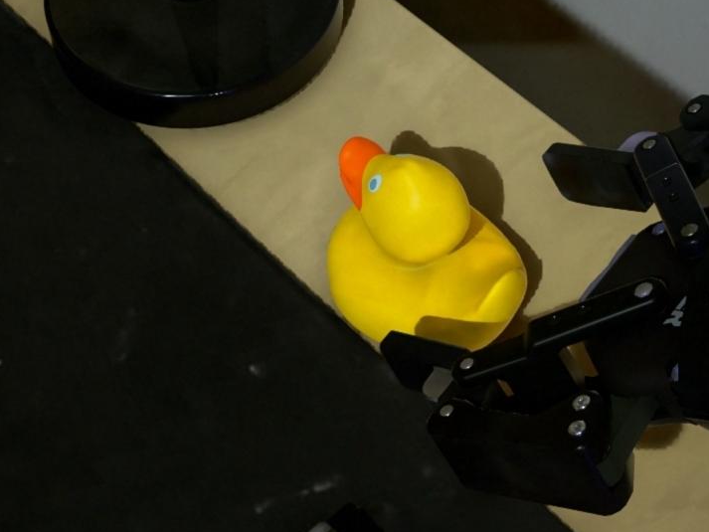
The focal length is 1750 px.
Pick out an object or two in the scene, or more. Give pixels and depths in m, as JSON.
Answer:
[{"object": "yellow rubber duck", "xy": [384, 257], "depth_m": 0.614}]

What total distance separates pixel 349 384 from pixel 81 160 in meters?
0.145

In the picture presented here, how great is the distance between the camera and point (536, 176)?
0.665 meters

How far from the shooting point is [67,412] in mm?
617

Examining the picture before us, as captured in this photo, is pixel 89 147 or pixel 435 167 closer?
pixel 435 167

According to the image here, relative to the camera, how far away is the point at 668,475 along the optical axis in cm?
59.5

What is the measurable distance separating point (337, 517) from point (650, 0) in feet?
2.221

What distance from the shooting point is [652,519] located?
58.7 centimetres

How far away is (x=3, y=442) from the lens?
24.07 inches

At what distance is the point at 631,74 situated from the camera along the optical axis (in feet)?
4.110

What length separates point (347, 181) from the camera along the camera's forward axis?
23.82 inches

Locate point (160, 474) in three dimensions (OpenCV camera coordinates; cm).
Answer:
(-6.7, 7.2, 60.2)

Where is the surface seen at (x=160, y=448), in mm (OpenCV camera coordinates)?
(-67, 64, 607)

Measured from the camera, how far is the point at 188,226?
2.155 feet

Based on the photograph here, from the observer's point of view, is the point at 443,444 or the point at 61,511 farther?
the point at 61,511

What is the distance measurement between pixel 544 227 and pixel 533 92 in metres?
0.737

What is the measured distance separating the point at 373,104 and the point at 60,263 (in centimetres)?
13.8

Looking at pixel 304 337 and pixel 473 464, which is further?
pixel 304 337
